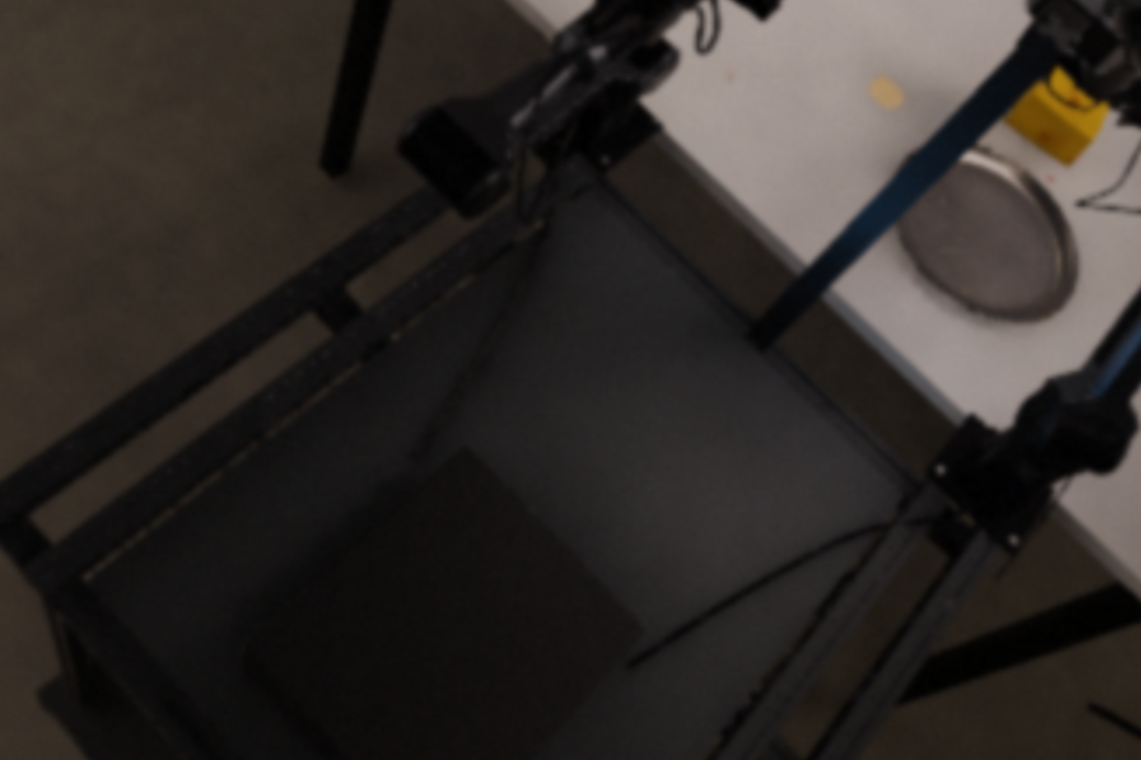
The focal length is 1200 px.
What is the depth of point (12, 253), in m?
1.895
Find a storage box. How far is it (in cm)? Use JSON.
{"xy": [498, 653], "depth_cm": 101.3}
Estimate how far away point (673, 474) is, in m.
1.223
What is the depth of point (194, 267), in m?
1.977
